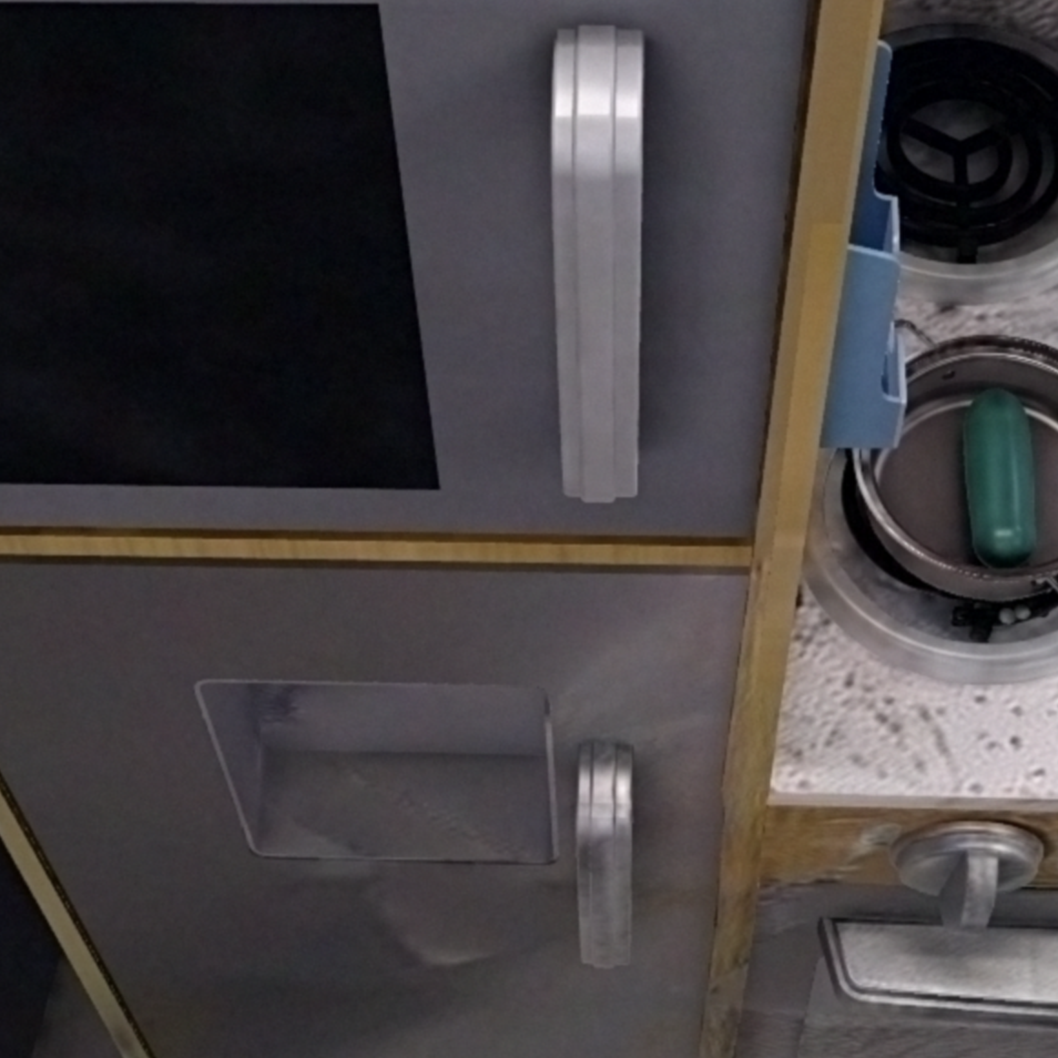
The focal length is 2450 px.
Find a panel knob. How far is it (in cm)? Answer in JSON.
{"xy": [976, 878], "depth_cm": 88.7}
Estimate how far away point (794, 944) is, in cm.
101.8
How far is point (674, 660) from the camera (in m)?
0.79
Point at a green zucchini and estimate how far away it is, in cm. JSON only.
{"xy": [1007, 521], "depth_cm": 86.6}
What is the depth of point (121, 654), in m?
0.80
